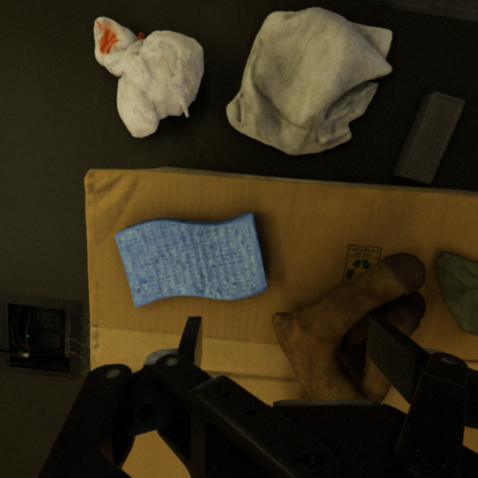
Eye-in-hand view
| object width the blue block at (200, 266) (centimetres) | 6.0 |
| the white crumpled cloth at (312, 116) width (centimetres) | 19.4 |
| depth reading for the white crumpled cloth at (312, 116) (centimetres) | 43.8 |
